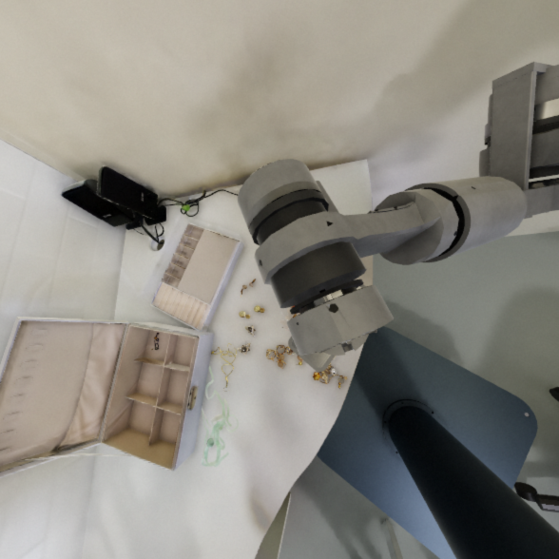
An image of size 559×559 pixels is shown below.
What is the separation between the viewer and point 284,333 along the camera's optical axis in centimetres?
46.3

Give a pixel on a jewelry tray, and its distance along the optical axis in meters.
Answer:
[165, 294], 0.503 meters

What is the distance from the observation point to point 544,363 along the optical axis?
1.01 meters

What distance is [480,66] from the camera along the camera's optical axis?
0.32 m

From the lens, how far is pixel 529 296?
1046 millimetres

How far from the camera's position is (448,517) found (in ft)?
1.48

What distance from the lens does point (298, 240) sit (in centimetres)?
9.5

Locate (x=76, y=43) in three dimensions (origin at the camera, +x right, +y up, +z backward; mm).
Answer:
(-255, 295, -228)

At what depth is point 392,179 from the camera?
57.3 cm

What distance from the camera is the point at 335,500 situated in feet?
3.47

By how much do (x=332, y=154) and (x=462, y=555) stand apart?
711 mm

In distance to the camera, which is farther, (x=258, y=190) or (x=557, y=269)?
(x=557, y=269)

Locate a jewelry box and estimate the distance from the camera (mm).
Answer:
(109, 385), 445 mm

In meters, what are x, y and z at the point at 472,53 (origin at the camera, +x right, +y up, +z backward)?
(0.253, 0.309, -0.298)

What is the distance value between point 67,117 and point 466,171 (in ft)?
2.77

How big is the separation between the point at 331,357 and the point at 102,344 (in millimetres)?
459

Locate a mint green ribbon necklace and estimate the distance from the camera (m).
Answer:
[216,418], 0.457 m

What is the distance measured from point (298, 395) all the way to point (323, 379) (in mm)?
58

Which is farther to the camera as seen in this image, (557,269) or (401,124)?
(557,269)

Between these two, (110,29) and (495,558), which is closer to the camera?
(110,29)
